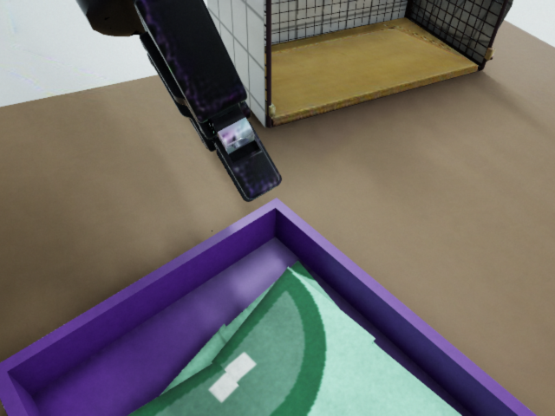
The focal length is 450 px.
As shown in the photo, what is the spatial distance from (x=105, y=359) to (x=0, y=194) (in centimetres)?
20.5

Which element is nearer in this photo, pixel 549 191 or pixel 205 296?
pixel 205 296

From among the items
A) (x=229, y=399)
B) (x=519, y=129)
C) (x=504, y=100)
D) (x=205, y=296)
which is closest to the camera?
(x=229, y=399)

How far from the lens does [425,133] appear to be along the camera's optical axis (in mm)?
481

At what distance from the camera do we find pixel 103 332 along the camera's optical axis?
0.975ft

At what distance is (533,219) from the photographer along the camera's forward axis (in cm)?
39.5

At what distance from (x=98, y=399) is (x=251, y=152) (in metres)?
0.18

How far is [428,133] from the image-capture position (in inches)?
18.98

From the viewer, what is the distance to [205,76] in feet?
0.69

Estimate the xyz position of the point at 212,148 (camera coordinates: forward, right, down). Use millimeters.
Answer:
(282, -40, -37)

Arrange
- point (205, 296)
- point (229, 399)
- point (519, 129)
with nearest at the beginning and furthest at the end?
1. point (229, 399)
2. point (205, 296)
3. point (519, 129)

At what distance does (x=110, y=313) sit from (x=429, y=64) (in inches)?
18.72

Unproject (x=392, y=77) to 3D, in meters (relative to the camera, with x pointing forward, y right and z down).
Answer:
(0.541, 0.139, -0.158)

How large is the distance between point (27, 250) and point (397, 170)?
333 millimetres

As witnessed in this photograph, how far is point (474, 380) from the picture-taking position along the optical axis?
257 mm

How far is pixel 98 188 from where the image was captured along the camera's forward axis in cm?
41.9

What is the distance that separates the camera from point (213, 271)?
0.34 m

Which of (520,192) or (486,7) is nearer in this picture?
(520,192)

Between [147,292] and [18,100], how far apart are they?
0.34 metres

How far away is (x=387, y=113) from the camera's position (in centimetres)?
50.6

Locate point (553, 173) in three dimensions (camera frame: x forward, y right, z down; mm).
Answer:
(438, 276, -34)

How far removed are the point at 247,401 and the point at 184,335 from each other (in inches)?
2.94

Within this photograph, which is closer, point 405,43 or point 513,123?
point 513,123
